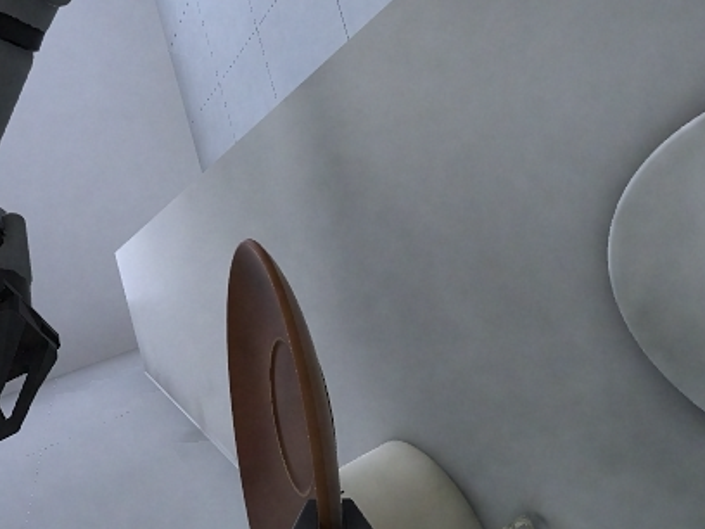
point (318, 382) depth from viewpoint ... 13 cm
more remote of point (692, 123) and point (258, 289) ... point (258, 289)
measured depth of point (303, 514) ... 12 cm
nearer of point (619, 248) and point (21, 68) ... point (619, 248)
Euclidean point (692, 123)–point (619, 248) ... 6 cm
depth at point (410, 457) ... 37 cm
